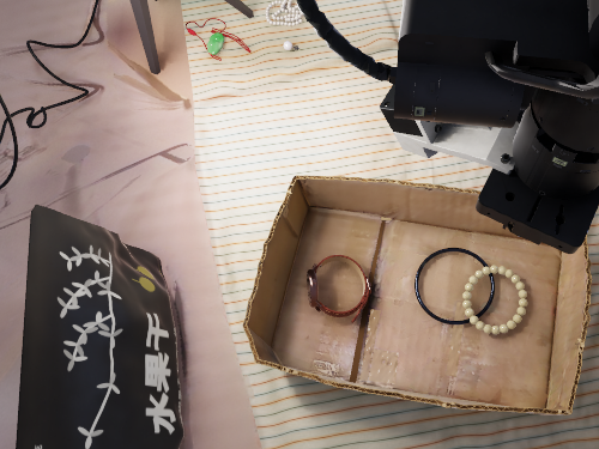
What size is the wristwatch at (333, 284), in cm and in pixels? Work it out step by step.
Actual size ~ 5.7 cm
Edge pixels: (306, 275), (368, 296)
Size in the image = sqrt((368 - 306)**2 + (296 - 275)**2) = 65 px
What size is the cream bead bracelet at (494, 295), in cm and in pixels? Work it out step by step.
Actual size ~ 5.8 cm
Edge pixels: (494, 266), (494, 333)
Size in the image = 333 - 266 = 67 px
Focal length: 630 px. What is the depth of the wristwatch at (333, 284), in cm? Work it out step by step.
Depth = focal length * actual size / size in the image = 630 * 5.7 / 65 = 55.2 cm
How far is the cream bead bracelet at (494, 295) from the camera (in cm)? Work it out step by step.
Depth = focal length * actual size / size in the image = 630 * 5.8 / 67 = 54.5 cm
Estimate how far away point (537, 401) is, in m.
0.51
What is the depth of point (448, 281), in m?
0.56
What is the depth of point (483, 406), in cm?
45.7
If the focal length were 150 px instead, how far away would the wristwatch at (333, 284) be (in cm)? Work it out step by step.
Depth = focal length * actual size / size in the image = 150 * 5.7 / 65 = 13.2 cm
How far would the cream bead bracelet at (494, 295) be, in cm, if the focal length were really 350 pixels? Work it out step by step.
Depth = focal length * actual size / size in the image = 350 * 5.8 / 67 = 30.3 cm
